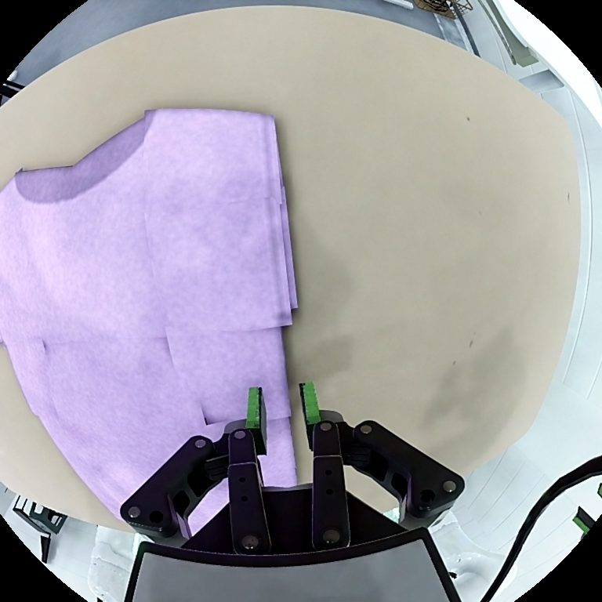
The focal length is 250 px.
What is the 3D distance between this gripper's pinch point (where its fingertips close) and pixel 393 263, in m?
0.119

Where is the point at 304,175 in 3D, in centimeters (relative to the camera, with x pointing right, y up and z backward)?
(0.2, 7.8, -14.4)

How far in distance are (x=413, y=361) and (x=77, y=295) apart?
0.268m

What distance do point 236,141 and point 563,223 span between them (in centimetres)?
40.2

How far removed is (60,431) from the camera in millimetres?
144

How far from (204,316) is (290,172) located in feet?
0.336

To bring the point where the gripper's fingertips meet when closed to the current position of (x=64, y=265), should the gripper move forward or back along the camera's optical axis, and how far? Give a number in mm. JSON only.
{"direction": "back", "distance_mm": 31}

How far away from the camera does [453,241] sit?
0.572ft

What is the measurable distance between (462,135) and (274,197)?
171 millimetres

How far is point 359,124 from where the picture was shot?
139 millimetres

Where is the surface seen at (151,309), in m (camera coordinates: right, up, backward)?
(-0.095, -0.005, -0.142)

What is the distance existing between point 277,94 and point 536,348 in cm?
42.1

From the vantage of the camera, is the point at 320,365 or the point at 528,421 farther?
the point at 528,421

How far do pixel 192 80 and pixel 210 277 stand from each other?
136 mm

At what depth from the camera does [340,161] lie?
0.475 feet

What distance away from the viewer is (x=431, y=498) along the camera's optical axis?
64mm

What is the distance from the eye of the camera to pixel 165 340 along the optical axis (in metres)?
0.150

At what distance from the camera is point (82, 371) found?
139 mm

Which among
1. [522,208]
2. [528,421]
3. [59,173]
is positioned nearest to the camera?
[59,173]

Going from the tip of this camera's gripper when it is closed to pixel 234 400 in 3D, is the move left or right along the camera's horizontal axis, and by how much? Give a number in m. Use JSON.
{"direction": "left", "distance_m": 0.034}

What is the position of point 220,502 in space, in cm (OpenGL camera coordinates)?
(-7.8, -19.6, -18.3)

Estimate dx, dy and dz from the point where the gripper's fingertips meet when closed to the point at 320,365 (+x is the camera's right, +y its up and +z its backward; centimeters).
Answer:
(2.6, 1.5, -2.8)

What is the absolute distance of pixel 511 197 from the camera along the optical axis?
0.174 m

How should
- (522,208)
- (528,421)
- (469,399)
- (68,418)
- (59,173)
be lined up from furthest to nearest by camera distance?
1. (528,421)
2. (469,399)
3. (522,208)
4. (68,418)
5. (59,173)

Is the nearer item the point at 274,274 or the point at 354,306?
the point at 274,274

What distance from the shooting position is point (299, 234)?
0.154m

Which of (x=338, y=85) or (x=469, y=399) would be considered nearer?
(x=338, y=85)
